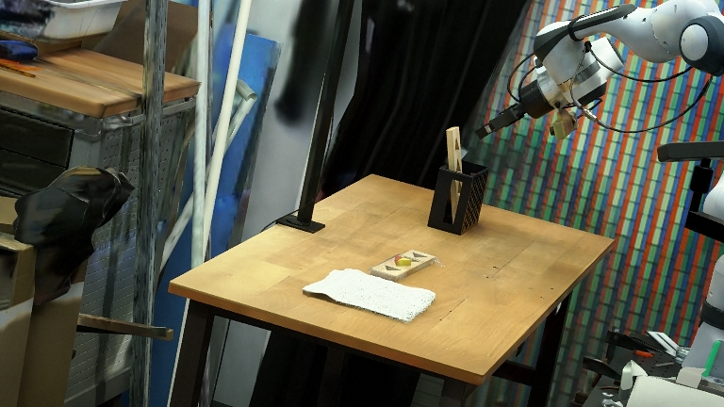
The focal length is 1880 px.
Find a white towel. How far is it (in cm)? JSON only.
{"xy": [353, 291], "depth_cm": 351.4}
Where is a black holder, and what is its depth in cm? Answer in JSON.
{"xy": [466, 198], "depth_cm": 406.2}
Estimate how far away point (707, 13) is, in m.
3.630
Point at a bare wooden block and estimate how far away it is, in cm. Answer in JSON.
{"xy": [453, 162], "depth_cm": 409.4}
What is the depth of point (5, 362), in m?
3.688
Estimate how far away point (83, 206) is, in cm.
362.4
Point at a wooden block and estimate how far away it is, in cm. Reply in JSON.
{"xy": [386, 268], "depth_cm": 365.9}
